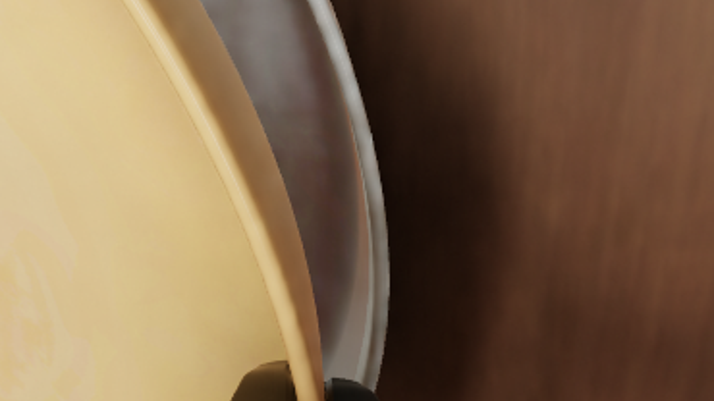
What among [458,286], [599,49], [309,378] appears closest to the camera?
[309,378]

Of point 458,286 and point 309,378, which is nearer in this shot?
point 309,378

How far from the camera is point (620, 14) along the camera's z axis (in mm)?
110

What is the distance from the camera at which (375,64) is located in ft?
0.405

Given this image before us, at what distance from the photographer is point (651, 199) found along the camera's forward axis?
0.398ft

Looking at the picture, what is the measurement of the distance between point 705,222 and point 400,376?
56 mm

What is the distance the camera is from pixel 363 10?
12.0cm

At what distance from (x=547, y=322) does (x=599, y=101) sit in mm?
37

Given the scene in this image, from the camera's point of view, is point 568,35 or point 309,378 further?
point 568,35

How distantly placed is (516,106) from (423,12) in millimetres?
18

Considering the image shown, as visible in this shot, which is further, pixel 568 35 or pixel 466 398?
pixel 466 398

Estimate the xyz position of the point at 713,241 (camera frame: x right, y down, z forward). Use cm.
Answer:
(4.7, 0.5, 12.2)

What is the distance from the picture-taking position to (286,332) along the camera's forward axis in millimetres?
71

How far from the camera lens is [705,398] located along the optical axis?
0.134 meters

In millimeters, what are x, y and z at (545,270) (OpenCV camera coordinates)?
(27, 10, 132)

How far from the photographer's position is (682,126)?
0.115m

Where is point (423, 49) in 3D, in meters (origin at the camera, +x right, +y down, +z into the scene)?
(0.009, -0.021, 0.120)

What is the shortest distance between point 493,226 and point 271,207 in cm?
6.4

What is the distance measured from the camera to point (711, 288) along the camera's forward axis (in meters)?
0.125

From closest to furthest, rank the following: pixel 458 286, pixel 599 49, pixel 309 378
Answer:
pixel 309 378 → pixel 599 49 → pixel 458 286

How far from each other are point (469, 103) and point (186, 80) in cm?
6.6

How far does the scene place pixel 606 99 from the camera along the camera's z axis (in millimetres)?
116
